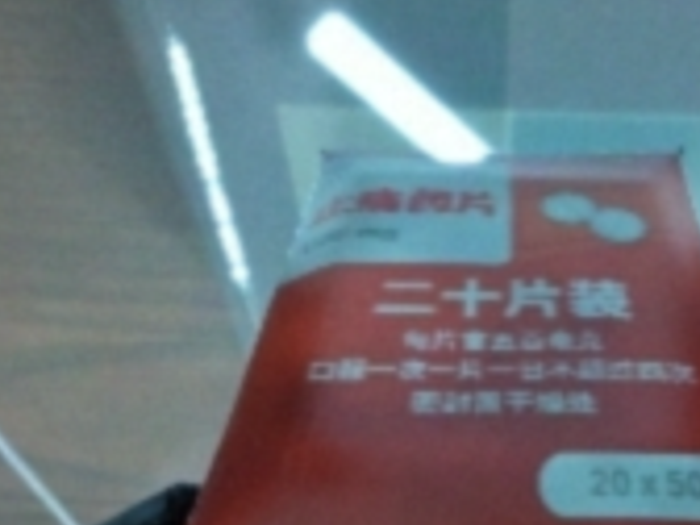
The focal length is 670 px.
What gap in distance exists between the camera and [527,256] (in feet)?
0.31

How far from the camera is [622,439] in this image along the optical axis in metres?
0.07

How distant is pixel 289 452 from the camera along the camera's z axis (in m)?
0.08

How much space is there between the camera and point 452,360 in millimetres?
81

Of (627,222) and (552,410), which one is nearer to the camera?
(552,410)

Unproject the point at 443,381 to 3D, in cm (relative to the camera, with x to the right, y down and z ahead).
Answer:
(1.2, 1.5, 7.9)

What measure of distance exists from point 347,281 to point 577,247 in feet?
0.11

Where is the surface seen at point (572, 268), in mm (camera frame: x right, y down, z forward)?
(32, 2, 91)

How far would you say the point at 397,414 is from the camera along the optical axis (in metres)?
0.08

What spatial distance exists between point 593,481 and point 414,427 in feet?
0.07

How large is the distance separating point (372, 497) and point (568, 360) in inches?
1.10

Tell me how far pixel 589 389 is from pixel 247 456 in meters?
0.04

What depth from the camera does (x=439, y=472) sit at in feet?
0.23

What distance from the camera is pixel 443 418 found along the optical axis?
75 mm

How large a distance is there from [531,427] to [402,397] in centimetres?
1.6

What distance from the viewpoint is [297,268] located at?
10.4 centimetres

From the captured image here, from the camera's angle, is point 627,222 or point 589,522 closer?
point 589,522

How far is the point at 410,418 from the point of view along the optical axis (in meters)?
0.08

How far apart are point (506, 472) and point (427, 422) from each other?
0.035ft

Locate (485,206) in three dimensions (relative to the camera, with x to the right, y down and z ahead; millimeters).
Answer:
(23, -8, 106)
